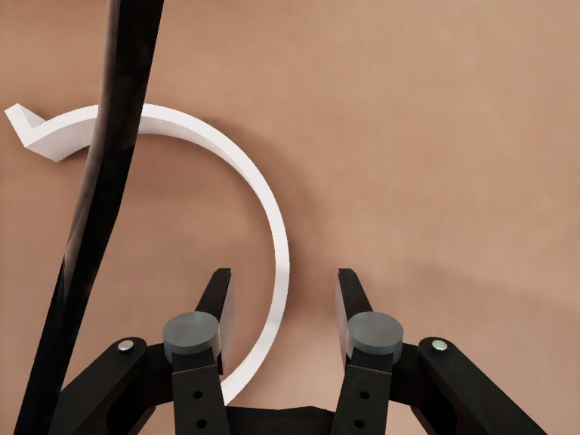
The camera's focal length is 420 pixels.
Prompt: Say how far the spot at (x=64, y=432) is from the white curved band at (x=232, y=154). I need it in millimeters. Write numbers in words.
Response: One hundred thirty-four millimetres.

Prompt: The white curved band at (x=232, y=154): more than 100 millimetres from the lens or not? (yes/no)
Response: Yes.

Prompt: How far back from the lens is the spot at (x=553, y=41) (millimeters)? Write numbers in words.
Response: Two hundred forty-two millimetres.

Prompt: the spot at (x=64, y=432) vs the spot at (x=324, y=273), which is further away
Response: The spot at (x=324, y=273).

Prompt: What depth does the camera see the spot at (x=559, y=66) at (millimeters)? Write numbers in words.
Response: Two hundred forty millimetres.

Prompt: In this photo, does the spot at (x=185, y=183) lie less than 400 millimetres from the point the shot was taken from? (yes/no)
Response: Yes.

